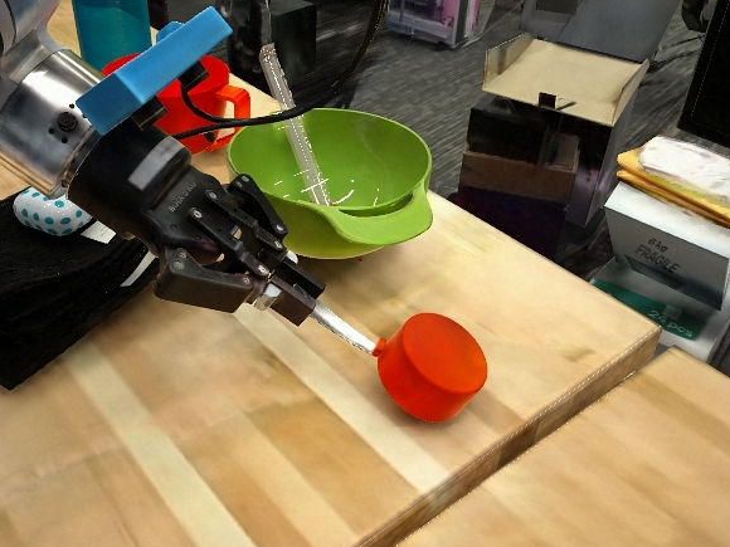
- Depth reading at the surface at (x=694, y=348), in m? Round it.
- 1.72 meters, roughly.
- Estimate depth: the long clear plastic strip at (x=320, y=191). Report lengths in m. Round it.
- Somewhere near 0.69 meters.
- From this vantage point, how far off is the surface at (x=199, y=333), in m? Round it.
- The camera is 0.58 meters from the surface at (x=199, y=333).
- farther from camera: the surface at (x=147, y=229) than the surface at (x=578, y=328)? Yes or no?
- no
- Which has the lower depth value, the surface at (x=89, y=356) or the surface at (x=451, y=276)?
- It's the surface at (x=89, y=356).
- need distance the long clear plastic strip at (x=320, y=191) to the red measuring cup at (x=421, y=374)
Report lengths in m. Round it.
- I'd say 0.26 meters.
